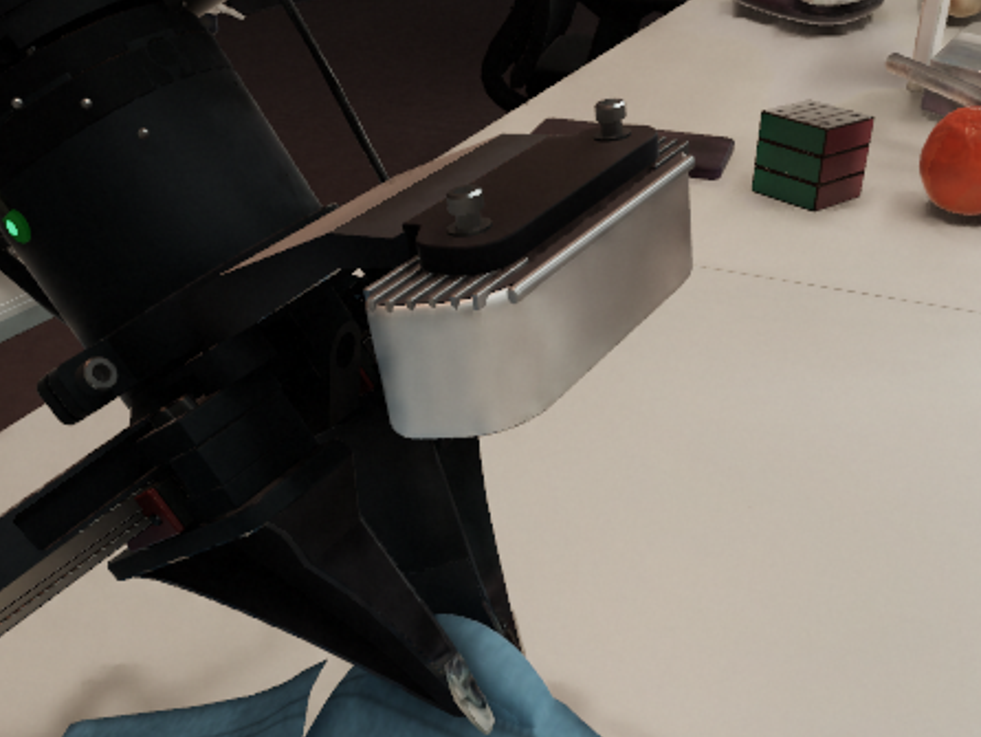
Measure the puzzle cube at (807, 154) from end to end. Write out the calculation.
True span ≈ 8.0 cm
Endpoints: (756, 145), (866, 165)
Apparent span = √((866 − 756)² + (165 − 145)²) = 112 px
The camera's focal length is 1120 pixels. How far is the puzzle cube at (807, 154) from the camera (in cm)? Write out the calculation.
Distance = focal length × true span ÷ apparent span = 1120 × 8.0 ÷ 112 = 80.0 cm
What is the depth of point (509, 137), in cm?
20.9
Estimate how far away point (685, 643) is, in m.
0.40
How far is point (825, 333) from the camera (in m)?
0.62
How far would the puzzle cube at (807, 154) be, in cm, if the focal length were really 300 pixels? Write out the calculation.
Distance = focal length × true span ÷ apparent span = 300 × 8.0 ÷ 112 = 21.4 cm
